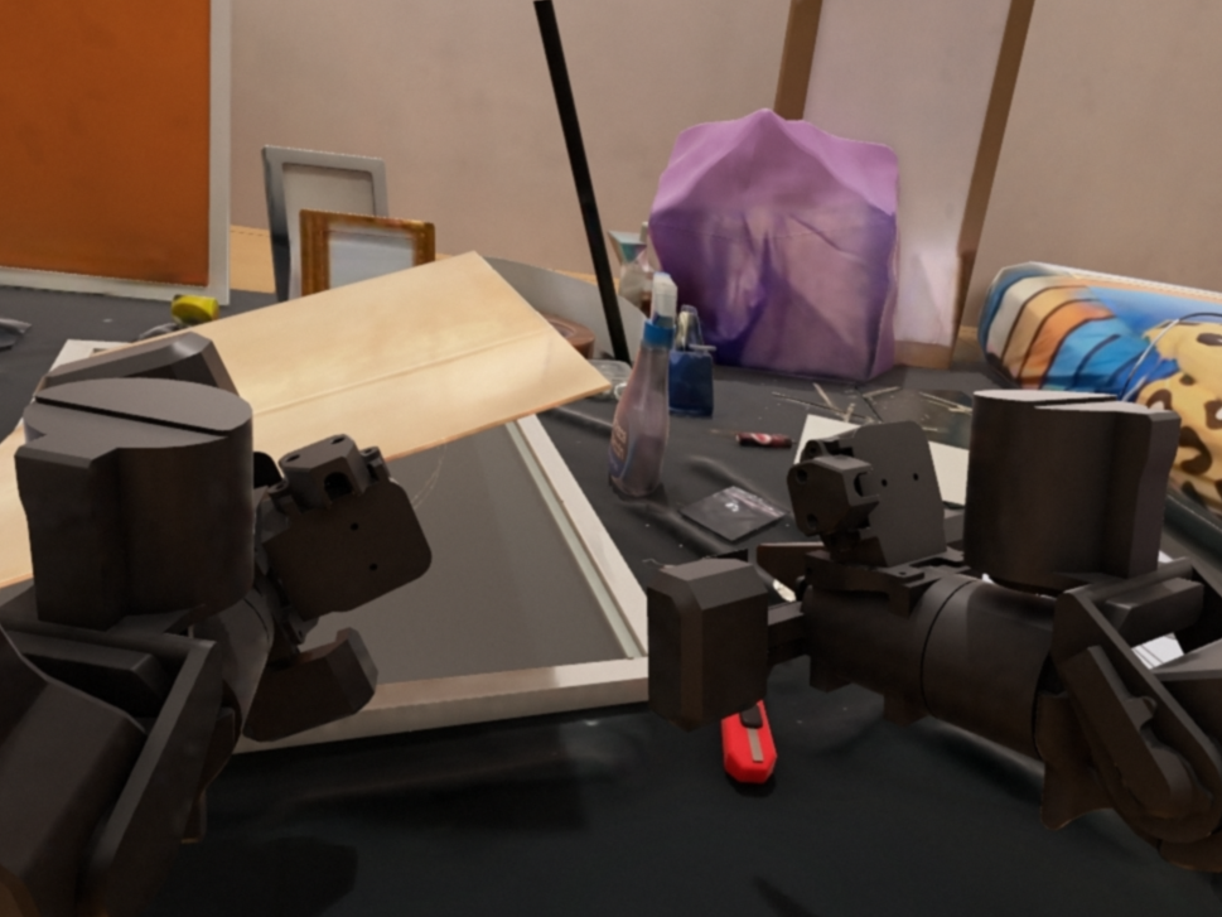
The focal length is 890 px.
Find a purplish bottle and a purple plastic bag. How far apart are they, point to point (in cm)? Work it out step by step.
Purplish bottle: pixel (628, 454), depth: about 85.0 cm
Purple plastic bag: pixel (795, 211), depth: about 123.0 cm
Offset across the image: about 40.2 cm
Depth offset = 123.0 - 85.0 = 38.0 cm
Total distance = sqrt(offset across the image^2 + depth offset^2) = sqrt(40.2^2 + 38.0^2) = 55.3 cm
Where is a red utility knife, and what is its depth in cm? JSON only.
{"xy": [749, 754], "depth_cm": 53.8}
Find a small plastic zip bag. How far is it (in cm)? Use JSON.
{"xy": [733, 507], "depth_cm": 87.9}
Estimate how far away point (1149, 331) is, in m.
1.222
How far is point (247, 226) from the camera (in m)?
1.536
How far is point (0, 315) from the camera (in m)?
0.946
